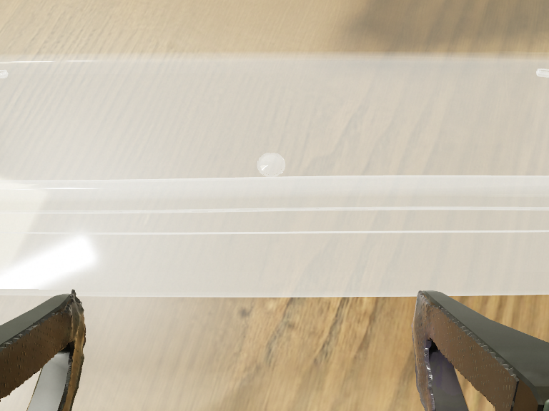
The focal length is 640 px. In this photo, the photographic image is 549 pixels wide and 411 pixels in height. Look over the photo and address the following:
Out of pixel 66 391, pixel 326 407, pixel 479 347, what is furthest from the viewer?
pixel 326 407

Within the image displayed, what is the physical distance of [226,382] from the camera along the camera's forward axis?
0.745ft

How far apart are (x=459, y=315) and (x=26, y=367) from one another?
3.87 inches

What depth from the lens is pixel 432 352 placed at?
0.171m

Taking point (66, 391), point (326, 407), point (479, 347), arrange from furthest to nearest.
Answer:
point (326, 407) > point (66, 391) > point (479, 347)

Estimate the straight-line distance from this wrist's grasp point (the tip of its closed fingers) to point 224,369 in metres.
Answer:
0.056

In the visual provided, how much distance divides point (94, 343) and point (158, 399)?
0.105 feet

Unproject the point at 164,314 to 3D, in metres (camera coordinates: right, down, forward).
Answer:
(-0.041, 0.040, 0.238)

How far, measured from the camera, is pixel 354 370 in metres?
0.229

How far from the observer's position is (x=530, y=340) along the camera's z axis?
0.430 feet

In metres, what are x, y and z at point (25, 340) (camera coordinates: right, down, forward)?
(-0.055, 0.030, 0.141)

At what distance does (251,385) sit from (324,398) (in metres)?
0.026

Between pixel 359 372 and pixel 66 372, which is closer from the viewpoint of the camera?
pixel 66 372

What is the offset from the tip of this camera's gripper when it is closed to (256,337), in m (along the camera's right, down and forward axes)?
(0.001, 0.018, 0.052)

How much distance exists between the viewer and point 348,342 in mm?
233

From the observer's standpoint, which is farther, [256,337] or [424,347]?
[256,337]

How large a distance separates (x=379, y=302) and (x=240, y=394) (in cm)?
6.1

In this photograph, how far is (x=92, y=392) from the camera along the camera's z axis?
8.88 inches

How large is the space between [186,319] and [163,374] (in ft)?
0.071

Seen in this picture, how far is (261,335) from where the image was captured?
0.235 m

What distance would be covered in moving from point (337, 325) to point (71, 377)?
0.333ft

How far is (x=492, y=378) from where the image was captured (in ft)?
0.407

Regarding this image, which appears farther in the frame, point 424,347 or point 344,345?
point 344,345

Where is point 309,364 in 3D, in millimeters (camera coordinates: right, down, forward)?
(13, 57, 230)

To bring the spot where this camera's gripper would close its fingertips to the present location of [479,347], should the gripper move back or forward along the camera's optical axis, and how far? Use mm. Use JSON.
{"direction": "back", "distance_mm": 52}

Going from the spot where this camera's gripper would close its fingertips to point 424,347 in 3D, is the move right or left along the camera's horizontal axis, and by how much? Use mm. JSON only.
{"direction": "right", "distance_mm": 47}

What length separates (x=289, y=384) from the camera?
0.226 metres
